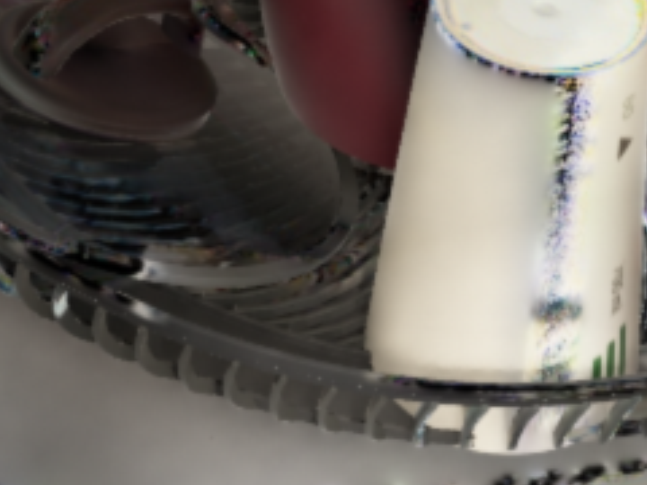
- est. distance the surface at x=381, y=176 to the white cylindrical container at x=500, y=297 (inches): 5.3
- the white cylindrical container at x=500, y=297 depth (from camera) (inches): 34.2
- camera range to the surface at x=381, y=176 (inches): 39.2
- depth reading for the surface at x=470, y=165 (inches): 33.2
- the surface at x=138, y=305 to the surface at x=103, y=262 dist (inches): 0.8
